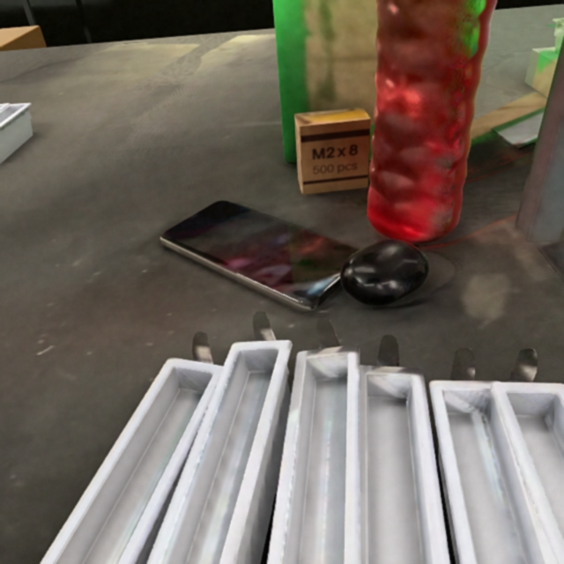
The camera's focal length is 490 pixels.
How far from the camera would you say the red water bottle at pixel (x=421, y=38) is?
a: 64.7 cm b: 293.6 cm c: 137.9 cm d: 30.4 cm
d
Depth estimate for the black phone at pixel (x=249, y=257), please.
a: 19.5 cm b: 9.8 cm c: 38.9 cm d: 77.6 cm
c
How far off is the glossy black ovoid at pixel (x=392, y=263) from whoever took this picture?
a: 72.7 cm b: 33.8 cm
b
